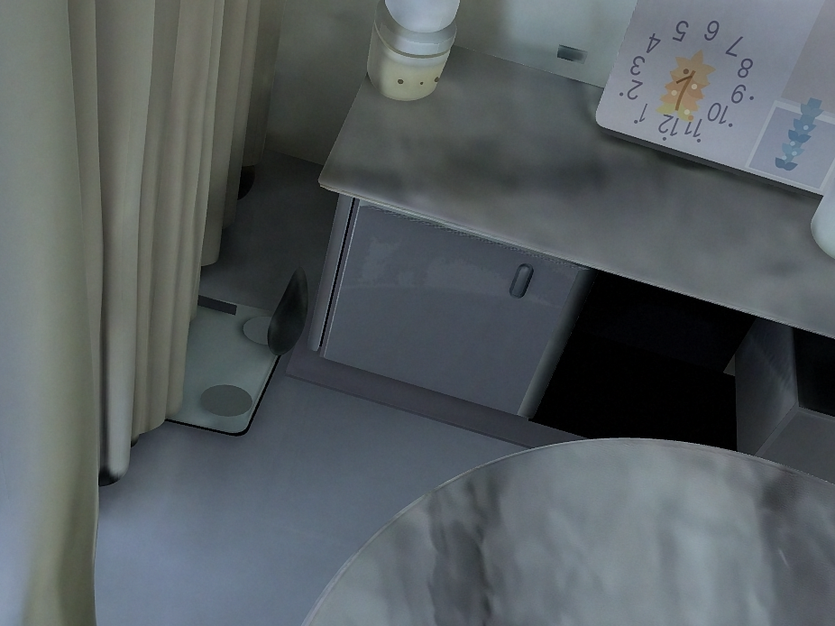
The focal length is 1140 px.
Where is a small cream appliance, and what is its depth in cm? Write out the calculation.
Location: (395, 55)
Edge pixels: (370, 41), (449, 53)
Size in the image = sqrt((449 - 370)^2 + (53 - 41)^2) = 80 px
Physical size: about 10.7 cm
Distance from the camera = focal length * physical size / size in the image = 1140 * 10.7 / 80 = 152.5 cm
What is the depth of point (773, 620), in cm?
112.9
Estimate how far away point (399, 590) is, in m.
1.07
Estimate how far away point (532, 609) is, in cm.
108.5
